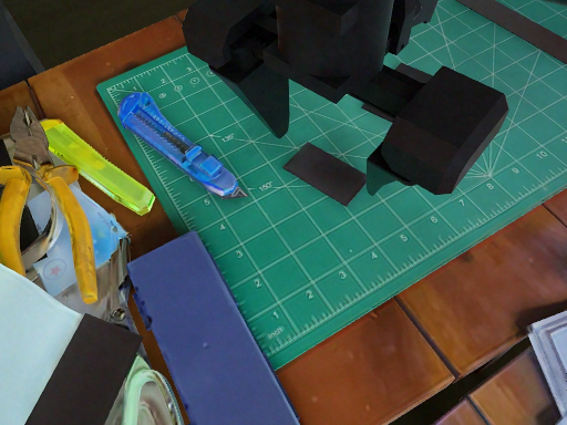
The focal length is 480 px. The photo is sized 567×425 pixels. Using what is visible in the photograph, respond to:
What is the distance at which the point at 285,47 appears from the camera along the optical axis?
23.9 centimetres

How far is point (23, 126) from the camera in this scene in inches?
14.68

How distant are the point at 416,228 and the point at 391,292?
5.1 cm

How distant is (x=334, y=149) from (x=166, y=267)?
155mm

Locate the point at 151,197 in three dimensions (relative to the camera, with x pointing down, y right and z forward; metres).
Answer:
(-0.011, -0.097, 0.349)

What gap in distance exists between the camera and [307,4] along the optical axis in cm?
20.7

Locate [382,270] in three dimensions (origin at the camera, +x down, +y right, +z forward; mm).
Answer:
(38, 65, 311)

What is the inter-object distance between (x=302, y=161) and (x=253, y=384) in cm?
17.0

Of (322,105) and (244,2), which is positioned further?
(322,105)

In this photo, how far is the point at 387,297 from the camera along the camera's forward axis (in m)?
0.302

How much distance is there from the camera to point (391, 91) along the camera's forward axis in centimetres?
24.4

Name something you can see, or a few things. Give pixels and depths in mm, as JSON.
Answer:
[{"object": "ruler", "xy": [498, 11], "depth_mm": 437}, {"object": "blue utility knife", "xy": [152, 121], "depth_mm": 390}, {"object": "yellow handled pliers", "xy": [14, 185], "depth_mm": 332}, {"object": "dark blue pencil case", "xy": [222, 359], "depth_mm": 268}]

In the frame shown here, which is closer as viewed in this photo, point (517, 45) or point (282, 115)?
point (282, 115)

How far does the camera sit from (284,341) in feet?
0.955

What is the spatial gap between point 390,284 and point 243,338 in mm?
101

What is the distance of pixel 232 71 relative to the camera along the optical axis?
0.967ft

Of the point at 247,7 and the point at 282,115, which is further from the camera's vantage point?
the point at 282,115

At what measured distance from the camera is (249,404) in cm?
25.4
